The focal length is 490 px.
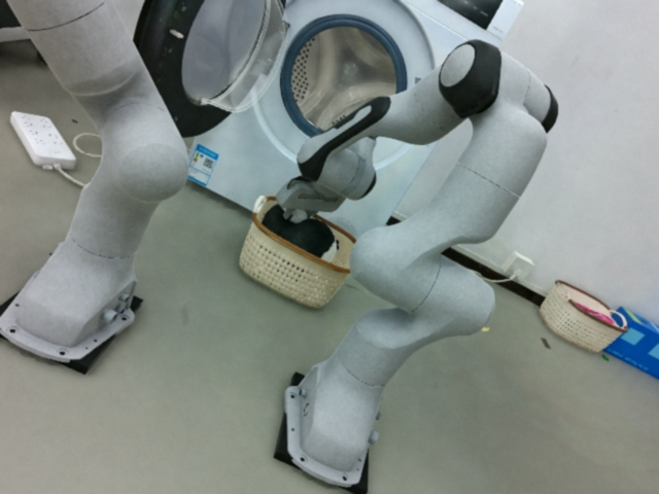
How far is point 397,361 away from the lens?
0.830 metres

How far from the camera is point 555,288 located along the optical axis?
77.93 inches

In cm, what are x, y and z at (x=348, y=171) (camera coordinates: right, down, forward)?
(4.0, -16.1, 104.6)

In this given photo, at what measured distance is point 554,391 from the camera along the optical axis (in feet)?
4.997

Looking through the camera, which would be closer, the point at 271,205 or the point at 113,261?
the point at 113,261

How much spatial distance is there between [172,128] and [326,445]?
0.556 metres

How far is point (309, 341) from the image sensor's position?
113.0cm

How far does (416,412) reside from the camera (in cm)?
110.6

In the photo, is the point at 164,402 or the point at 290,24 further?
the point at 290,24

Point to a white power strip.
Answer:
(40,138)

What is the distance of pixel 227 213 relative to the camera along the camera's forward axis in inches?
56.86

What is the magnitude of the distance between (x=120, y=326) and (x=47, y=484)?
29.0 cm

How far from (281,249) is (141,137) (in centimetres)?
53.9

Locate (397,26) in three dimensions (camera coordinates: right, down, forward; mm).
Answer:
(171, -552, 1230)

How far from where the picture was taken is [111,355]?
831 mm

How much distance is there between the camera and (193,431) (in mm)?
786

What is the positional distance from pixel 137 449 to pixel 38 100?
1.190 m

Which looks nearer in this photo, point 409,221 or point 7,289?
point 409,221

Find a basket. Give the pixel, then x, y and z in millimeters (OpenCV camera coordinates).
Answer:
(554, 293), at (901, 188, 1970)
